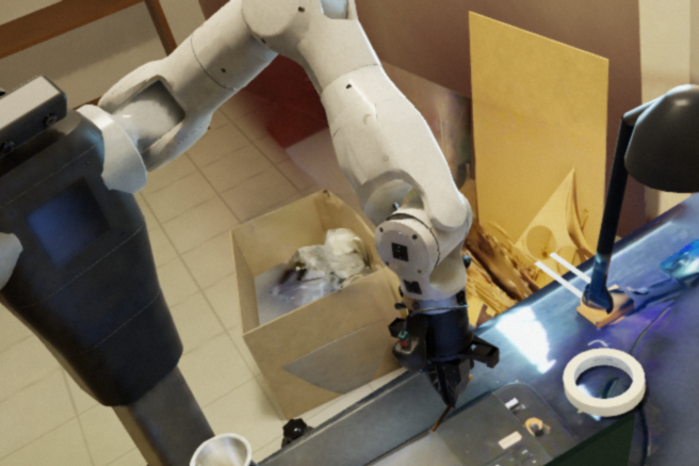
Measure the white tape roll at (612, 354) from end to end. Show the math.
True size ≈ 10.2 cm
Edges: (563, 382), (644, 382)
Size in pixels = 644 - 563 = 81 px
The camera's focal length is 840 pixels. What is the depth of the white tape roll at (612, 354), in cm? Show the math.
Depth = focal length · true size / size in pixels = 840 · 10.2 / 81 = 105.8 cm
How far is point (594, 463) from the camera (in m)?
0.79
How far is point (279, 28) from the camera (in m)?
0.95
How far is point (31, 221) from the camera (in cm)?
99.3
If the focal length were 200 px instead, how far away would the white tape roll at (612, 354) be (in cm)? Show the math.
Depth = focal length · true size / size in pixels = 200 · 10.2 / 81 = 25.2 cm
